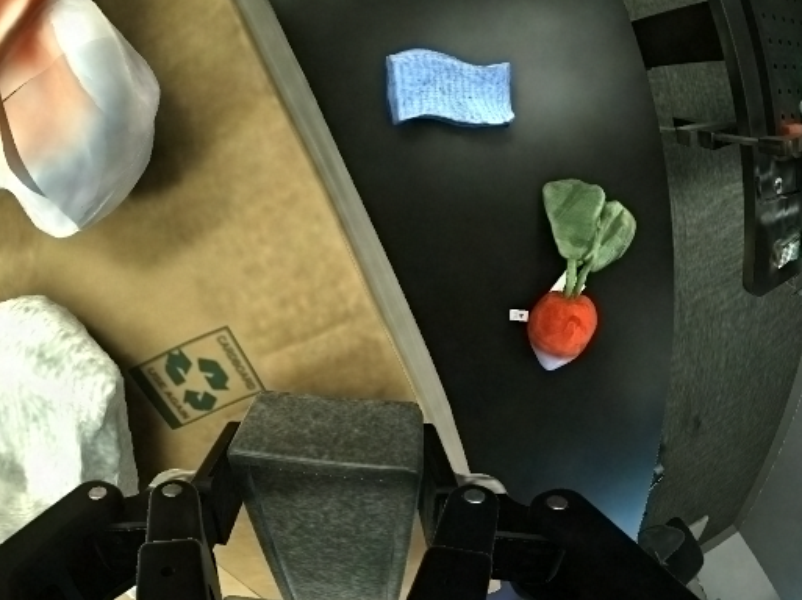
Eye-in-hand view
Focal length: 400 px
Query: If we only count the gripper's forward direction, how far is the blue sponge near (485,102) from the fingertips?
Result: Looking down the gripper's axis, the fingertips are behind the blue sponge by 220 millimeters.
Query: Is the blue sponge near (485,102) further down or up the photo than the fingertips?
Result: In the photo, the blue sponge near (485,102) appears further up.
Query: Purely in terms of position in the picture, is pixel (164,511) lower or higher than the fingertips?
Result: Pixel (164,511) is lower in the picture.
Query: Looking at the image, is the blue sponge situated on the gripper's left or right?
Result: The blue sponge lies to the gripper's right.
